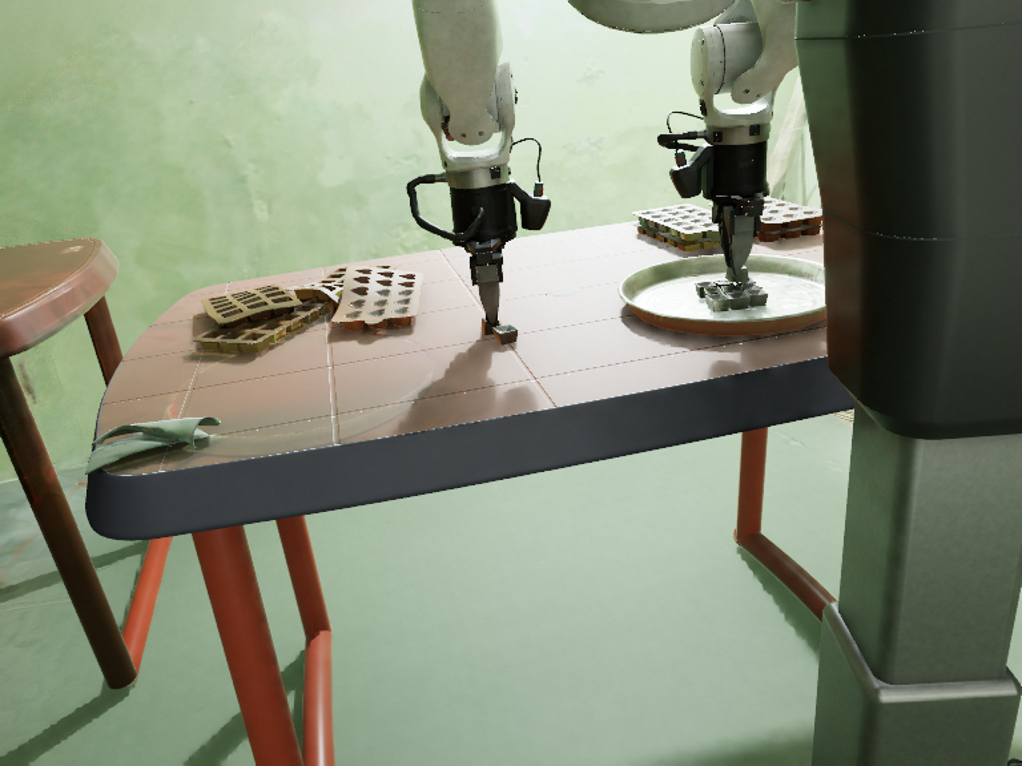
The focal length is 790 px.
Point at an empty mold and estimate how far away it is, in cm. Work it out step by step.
Location: (273, 297)
Endpoints: (209, 315), (295, 297)
Apparent span = sqrt((295 - 209)^2 + (315 - 297)^2) = 88 px
Physical span: about 12.2 cm
Distance = focal length * physical span / apparent span = 790 * 12.2 / 88 = 109.5 cm
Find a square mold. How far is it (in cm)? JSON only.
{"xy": [692, 217], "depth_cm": 135.0}
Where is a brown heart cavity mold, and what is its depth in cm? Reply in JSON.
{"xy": [402, 291], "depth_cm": 114.4}
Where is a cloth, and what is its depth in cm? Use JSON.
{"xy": [117, 447], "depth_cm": 76.8}
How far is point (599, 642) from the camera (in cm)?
157.3
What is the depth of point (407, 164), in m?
2.424
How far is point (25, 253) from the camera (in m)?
1.732
